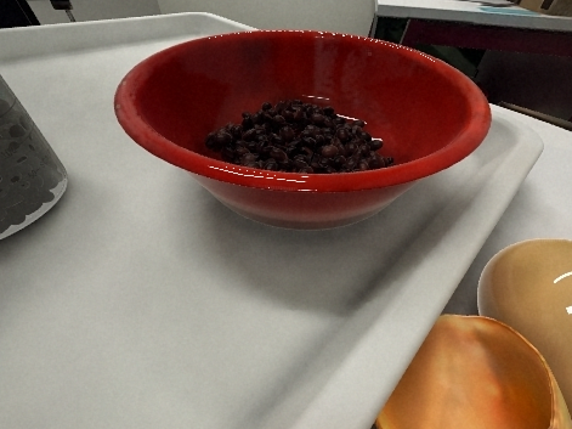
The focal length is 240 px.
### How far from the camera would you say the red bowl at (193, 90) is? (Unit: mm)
144 millimeters

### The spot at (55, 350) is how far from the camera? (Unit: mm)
95 millimeters

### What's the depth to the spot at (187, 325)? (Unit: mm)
98 millimeters

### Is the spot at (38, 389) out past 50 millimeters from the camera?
yes

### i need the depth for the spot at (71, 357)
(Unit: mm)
93 millimeters

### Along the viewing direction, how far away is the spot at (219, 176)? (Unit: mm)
66 millimeters

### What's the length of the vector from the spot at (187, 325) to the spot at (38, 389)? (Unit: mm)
44 millimeters

